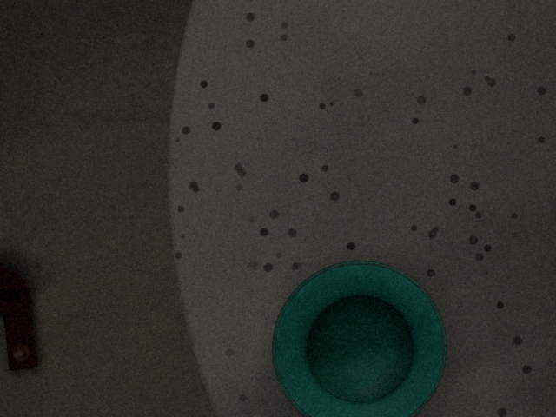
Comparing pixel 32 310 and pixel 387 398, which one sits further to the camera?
pixel 32 310

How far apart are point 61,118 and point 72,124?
1.2 cm

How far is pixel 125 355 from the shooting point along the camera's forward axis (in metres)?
0.948

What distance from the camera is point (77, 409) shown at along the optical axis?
0.945 m

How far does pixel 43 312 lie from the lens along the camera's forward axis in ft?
3.145

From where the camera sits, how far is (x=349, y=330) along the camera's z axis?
37.0 cm

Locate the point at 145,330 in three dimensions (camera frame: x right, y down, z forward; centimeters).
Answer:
(-11.4, 10.5, 94.9)

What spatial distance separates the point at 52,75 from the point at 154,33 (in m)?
0.098

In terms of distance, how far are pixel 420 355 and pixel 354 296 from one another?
3.6 centimetres

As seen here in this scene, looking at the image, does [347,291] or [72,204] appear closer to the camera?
[347,291]

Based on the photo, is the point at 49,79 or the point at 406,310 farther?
the point at 49,79

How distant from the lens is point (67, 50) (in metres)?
0.988

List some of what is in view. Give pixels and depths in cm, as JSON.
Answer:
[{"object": "teal cup", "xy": [373, 363], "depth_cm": 36.8}]

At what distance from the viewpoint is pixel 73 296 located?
0.958 metres

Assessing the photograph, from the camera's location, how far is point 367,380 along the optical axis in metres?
0.367

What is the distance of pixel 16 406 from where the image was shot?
37.40 inches

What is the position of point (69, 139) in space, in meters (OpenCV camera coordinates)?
(-0.185, -0.061, 0.977)

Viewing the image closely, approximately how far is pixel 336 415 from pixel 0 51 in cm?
74.6
